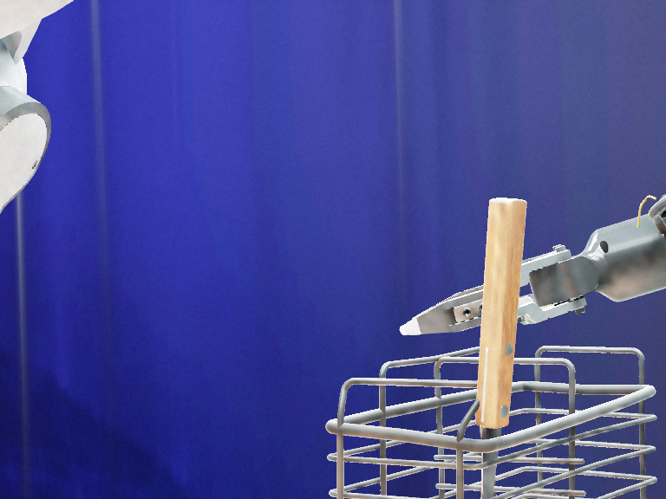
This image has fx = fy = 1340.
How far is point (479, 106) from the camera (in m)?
1.743
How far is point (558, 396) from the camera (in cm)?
168.8
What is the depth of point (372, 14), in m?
1.811
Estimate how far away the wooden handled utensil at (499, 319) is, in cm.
61.3
